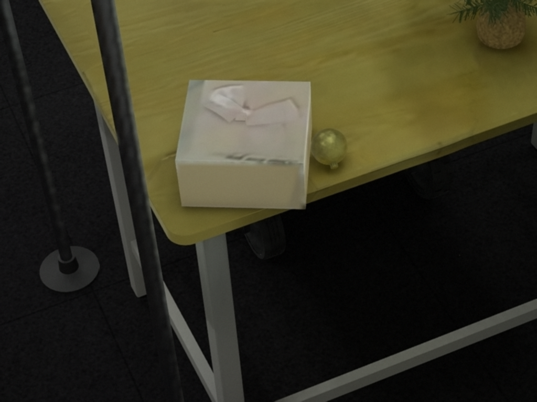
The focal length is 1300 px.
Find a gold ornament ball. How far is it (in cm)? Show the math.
Pixel: (330, 149)
Edge pixels: (320, 162), (338, 130)
Size in pixels = √((338 - 320)² + (162 - 130)²) = 37 px
Real size ≈ 4.9 cm
Depth = focal length × real size / size in pixels = 1300 × 4.9 / 37 = 172.2 cm
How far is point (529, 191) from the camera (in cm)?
269.9
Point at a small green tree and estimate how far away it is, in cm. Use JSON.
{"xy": [504, 23], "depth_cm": 185.5}
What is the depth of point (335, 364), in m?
2.427
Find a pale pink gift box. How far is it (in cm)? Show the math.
Pixel: (264, 147)
Edge pixels: (178, 142), (310, 145)
Size in pixels = √((310 - 178)² + (145 - 142)²) = 132 px
Real size ≈ 17.1 cm
Depth = focal length × real size / size in pixels = 1300 × 17.1 / 132 = 168.4 cm
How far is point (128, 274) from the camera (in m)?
2.601
